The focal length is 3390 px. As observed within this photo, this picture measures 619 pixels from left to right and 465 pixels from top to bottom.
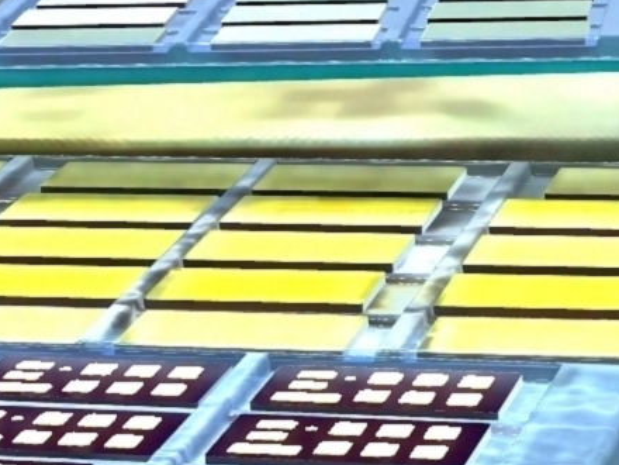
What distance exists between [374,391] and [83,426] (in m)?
0.121

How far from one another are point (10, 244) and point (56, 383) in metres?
0.253

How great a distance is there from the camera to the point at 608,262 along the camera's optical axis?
61.89 inches

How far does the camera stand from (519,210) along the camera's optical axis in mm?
1672

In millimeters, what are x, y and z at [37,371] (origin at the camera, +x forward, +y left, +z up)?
(1427, 115, -58)

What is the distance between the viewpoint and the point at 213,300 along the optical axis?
153.9cm

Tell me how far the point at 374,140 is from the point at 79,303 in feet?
1.205

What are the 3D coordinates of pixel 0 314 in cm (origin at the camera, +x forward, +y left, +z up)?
(153.1, 14.0, -3.7)

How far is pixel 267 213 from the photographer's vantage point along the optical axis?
1.688 metres

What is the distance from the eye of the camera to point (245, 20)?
2209mm

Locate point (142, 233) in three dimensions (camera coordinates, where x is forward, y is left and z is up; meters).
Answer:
(1.661, 0.082, 0.000)

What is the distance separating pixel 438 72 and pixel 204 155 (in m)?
0.267

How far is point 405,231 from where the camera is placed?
165.4 centimetres

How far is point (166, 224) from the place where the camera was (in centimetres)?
168.0

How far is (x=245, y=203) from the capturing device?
170.9 centimetres

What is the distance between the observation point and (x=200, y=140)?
1901 mm
